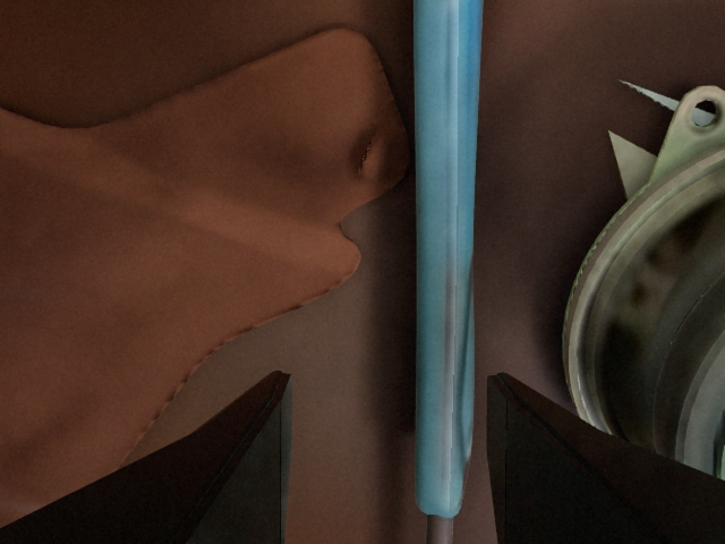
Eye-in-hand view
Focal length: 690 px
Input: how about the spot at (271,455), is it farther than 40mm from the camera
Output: Yep
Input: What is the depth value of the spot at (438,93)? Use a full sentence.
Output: The spot at (438,93) is at a depth of 102mm.
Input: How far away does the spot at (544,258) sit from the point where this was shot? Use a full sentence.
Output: From the look of it, the spot at (544,258) is 127mm from the camera.
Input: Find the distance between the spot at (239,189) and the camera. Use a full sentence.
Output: The estimated depth of the spot at (239,189) from the camera is 121mm.
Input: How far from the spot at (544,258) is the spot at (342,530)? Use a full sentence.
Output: The spot at (342,530) and the spot at (544,258) are 74mm apart.
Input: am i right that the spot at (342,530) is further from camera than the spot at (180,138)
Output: Yep
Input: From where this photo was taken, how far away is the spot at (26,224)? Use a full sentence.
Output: In camera coordinates, the spot at (26,224) has a depth of 121mm.
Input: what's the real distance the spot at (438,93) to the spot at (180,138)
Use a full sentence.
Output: The 3D distance between the spot at (438,93) and the spot at (180,138) comes to 46mm.
